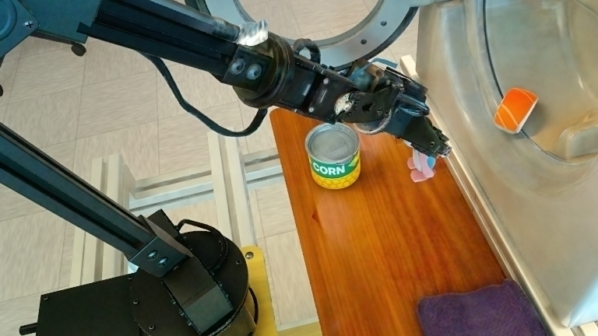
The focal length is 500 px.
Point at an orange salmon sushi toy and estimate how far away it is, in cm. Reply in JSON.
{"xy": [521, 102], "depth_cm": 50.2}
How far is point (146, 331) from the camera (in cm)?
39.4
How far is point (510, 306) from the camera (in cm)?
48.9
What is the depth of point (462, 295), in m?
0.505
